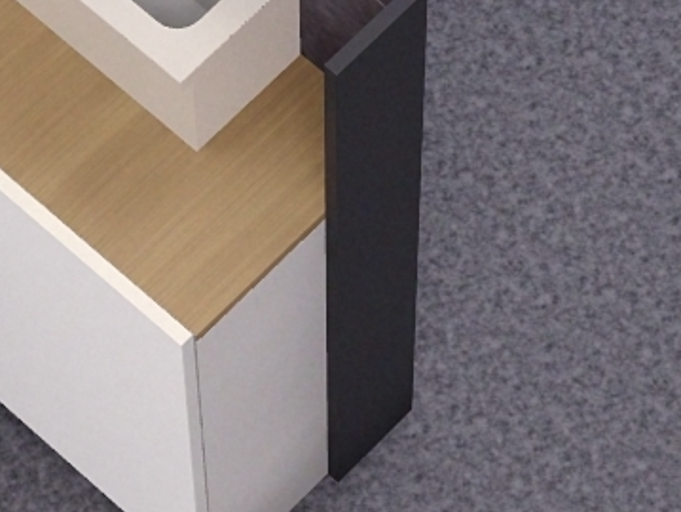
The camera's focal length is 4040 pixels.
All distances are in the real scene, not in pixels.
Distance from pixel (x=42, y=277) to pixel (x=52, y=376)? 0.19 metres
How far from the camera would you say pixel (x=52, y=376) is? 3.13 metres
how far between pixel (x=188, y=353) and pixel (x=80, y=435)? 0.36 metres
